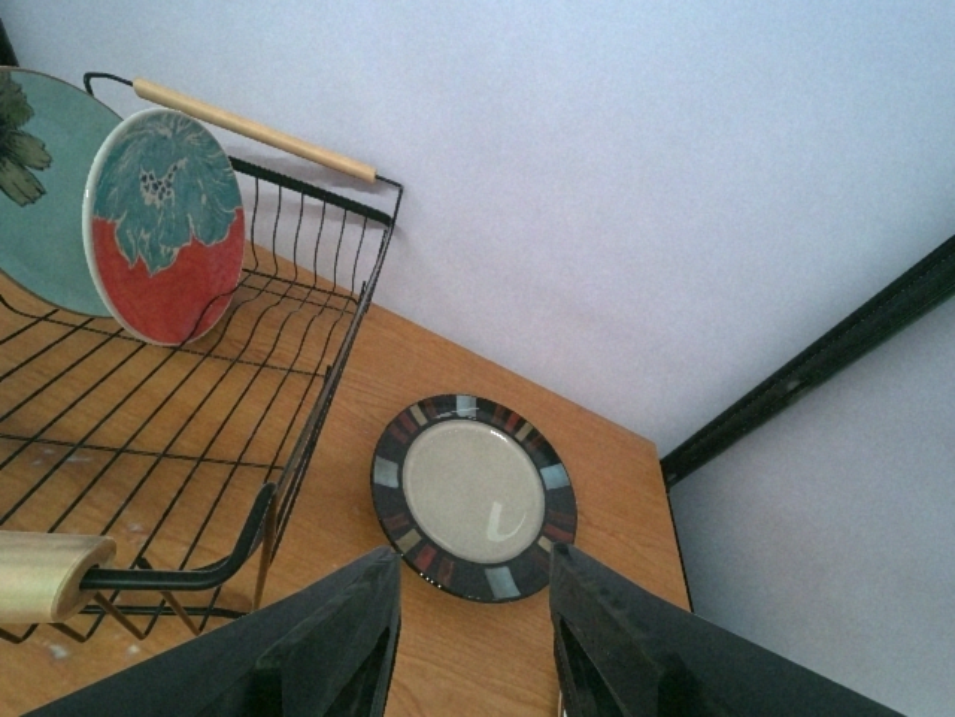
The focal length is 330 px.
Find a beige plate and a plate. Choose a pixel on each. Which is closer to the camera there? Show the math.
Beige plate: at (452, 477), depth ≈ 35.2 cm
Plate: at (158, 254), depth ≈ 31.1 cm
Compare the depths: 31.1 < 35.2
Answer: plate
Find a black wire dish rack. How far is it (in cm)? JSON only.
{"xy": [78, 569], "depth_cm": 8.1}
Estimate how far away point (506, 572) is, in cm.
28.8
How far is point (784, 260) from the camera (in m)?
0.360
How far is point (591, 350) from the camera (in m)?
0.484
